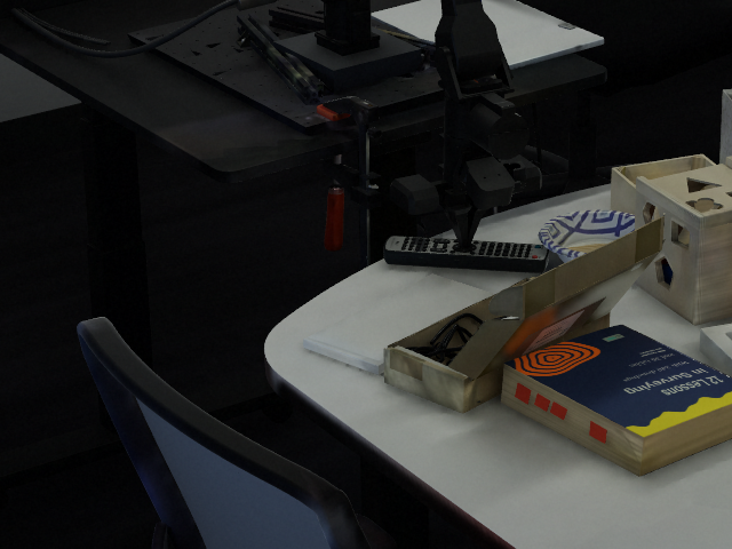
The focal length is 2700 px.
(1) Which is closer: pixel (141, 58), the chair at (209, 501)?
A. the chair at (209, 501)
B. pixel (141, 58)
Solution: A
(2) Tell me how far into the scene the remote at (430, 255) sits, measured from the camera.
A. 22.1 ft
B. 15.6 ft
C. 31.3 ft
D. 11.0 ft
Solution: D
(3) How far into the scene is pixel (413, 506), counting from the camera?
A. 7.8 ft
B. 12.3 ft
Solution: B
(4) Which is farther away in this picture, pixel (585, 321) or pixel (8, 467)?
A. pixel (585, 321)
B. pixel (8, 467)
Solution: B
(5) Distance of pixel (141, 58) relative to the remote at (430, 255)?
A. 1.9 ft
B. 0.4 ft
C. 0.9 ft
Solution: A
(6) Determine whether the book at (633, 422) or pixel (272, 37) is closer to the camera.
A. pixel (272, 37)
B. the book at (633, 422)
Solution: B
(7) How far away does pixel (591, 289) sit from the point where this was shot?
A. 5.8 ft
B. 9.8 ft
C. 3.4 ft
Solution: B
